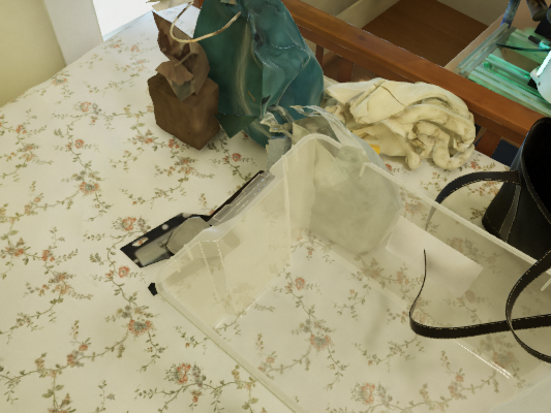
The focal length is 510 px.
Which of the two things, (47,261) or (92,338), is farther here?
(47,261)

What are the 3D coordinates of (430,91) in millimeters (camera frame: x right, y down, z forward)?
(312, -232, 1034)

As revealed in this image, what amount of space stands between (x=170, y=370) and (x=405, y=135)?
652 mm

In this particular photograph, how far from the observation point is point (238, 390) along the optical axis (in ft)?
2.865

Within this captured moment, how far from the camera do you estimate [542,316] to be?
2.373ft

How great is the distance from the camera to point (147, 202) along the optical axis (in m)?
1.089

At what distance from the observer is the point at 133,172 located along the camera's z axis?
3.723ft

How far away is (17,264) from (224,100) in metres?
0.562

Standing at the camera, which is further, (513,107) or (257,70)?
(513,107)

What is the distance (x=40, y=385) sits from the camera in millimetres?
864

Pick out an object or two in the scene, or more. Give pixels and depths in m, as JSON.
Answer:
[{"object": "crumpled cream cloth", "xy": [379, 121], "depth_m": 1.046}, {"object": "brown paper bag", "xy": [177, 108], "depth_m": 1.097}, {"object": "translucent plastic bag", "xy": [330, 176], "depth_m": 0.895}]

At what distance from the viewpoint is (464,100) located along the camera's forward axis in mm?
1124

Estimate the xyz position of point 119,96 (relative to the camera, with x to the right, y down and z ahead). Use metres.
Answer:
(-0.390, -0.275, 1.278)

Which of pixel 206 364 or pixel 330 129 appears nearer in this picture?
pixel 206 364

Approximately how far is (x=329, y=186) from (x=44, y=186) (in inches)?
24.69

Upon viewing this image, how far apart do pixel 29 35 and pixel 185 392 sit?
993mm

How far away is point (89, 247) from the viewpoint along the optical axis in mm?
1023

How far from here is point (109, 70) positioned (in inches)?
52.39
